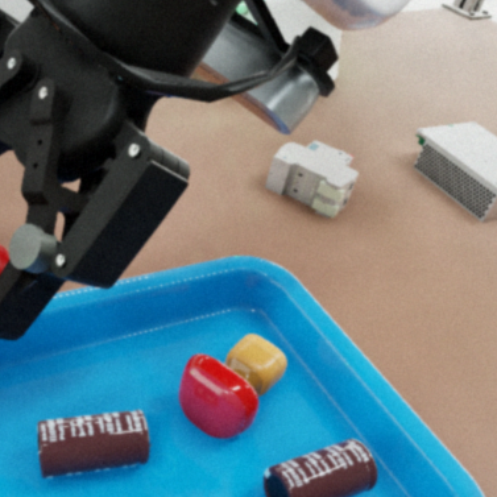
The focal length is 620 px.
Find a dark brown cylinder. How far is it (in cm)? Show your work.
Pixel: (98, 439)
Opposite edges: (38, 450), (148, 437)
Size in the image = sqrt((148 - 38)^2 + (450 - 437)^2) = 111 px
Actual size: about 6.1 cm
Depth = focal length * actual size / size in the image = 620 * 6.1 / 111 = 34.1 cm
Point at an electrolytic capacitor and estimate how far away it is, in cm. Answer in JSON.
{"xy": [297, 481], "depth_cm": 34.6}
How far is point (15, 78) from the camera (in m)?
0.246
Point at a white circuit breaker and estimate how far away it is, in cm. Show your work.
Pixel: (294, 166)
Opposite edges: (273, 157), (350, 191)
Size in the image = sqrt((350 - 273)^2 + (191 - 157)^2) = 84 px
Actual size: about 8.3 cm
Depth = focal length * actual size / size in the image = 620 * 8.3 / 84 = 61.3 cm
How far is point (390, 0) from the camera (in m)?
0.218
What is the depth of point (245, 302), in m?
0.489
